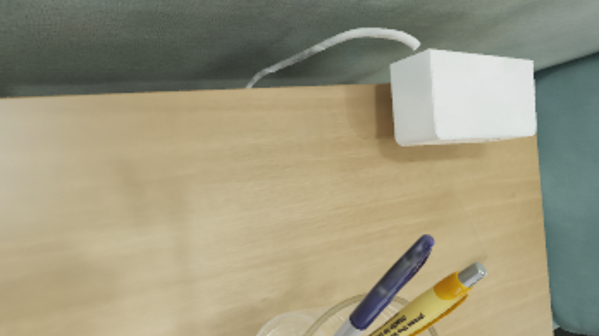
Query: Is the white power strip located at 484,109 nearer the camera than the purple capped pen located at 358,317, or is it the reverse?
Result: purple capped pen
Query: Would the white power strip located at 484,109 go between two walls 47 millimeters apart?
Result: No.
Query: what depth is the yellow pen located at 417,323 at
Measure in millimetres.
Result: 186
